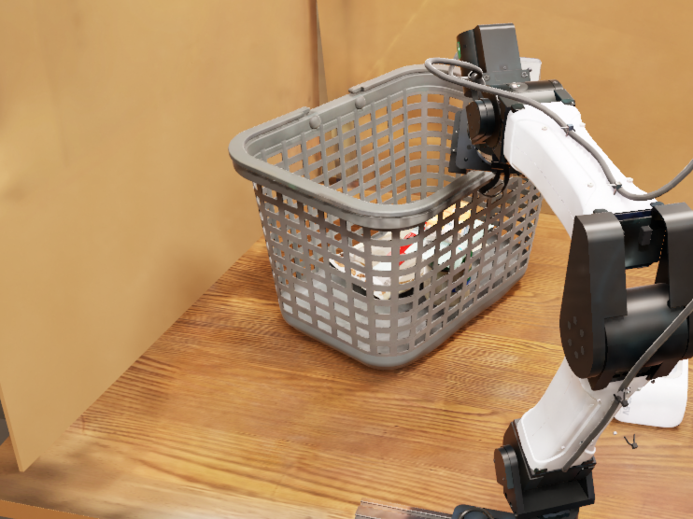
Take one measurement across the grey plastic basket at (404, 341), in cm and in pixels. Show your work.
Physical span ≈ 37.5 cm
Edge pixels: (347, 94), (446, 339)
Span in pixels = √((446 - 347)² + (339 - 94)²) = 264 px
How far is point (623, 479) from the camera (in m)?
1.141
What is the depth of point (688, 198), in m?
1.615
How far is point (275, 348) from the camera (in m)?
1.322
